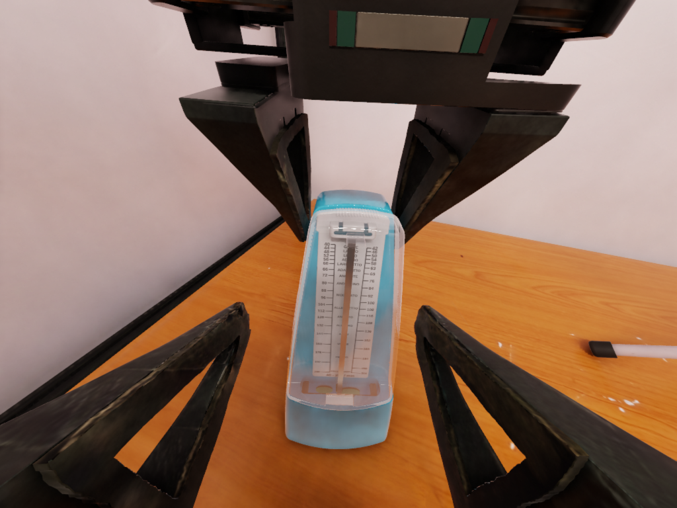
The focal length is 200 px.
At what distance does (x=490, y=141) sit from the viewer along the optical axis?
0.181ft

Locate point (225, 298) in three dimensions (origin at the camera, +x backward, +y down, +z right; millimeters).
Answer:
(-295, 66, -166)

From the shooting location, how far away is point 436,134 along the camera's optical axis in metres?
0.080

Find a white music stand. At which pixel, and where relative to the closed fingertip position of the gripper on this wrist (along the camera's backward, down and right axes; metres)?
(636, 350), offset (-0.125, 0.076, 0.337)

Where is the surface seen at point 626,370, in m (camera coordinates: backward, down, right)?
(-0.239, 0.139, 0.344)

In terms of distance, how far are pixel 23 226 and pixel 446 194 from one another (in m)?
0.374

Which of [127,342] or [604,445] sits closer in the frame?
[604,445]

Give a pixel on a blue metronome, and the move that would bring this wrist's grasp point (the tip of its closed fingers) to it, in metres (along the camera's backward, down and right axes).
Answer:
[318,426], offset (-0.052, 0.099, -0.012)

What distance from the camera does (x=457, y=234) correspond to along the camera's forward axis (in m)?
0.486

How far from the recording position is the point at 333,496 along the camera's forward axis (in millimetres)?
151

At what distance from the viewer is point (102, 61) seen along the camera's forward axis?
0.221 m

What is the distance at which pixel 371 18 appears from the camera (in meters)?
0.040

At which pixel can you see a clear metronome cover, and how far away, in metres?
[340,347], 0.106 metres

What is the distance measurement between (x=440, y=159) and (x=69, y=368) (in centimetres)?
44.1

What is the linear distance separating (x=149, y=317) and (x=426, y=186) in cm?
42.6

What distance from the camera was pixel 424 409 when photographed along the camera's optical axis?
7.80 inches

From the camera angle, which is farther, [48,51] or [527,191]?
[527,191]

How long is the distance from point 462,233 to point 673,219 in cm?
36.9

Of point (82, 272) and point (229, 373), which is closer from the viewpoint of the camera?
point (229, 373)

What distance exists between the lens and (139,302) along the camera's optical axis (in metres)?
0.312
